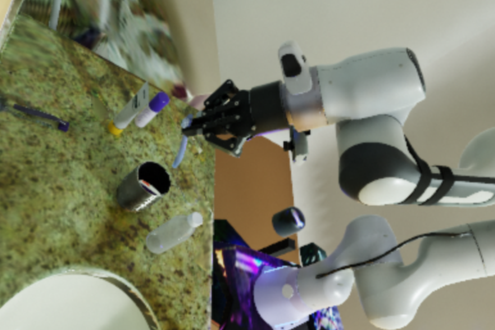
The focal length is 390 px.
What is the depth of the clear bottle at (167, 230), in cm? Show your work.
Physical span ≈ 5.1 cm
Edges: (163, 223), (176, 245)
Span in pixels = √((176 − 163)² + (245 − 223)²) = 26 px
Distance from the camera = focal length × physical span ÷ span in pixels = 390 × 5.1 ÷ 26 = 76.5 cm
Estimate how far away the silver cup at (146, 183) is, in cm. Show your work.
Physical span ≈ 12.1 cm
Edges: (123, 208), (164, 166)
Span in pixels = √((164 − 123)² + (208 − 166)²) = 59 px
Distance from the camera = focal length × physical span ÷ span in pixels = 390 × 12.1 ÷ 59 = 80.0 cm
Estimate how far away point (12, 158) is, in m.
0.722
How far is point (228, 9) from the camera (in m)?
1.973
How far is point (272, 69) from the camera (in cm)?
230.7
